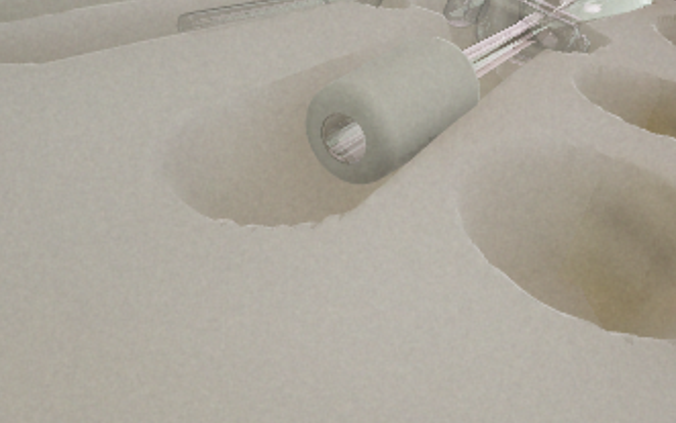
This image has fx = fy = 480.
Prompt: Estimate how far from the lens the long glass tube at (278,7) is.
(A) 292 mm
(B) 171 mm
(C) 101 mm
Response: C

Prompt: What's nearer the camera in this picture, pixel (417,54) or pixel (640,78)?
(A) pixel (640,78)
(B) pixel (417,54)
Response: B

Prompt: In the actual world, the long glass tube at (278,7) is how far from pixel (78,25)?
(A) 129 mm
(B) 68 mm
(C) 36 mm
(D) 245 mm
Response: C

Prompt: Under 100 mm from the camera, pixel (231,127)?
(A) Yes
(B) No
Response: A

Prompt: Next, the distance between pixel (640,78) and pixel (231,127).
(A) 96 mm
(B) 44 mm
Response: A

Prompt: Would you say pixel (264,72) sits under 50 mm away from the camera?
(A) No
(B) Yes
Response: A

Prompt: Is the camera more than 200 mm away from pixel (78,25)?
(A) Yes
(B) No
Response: B

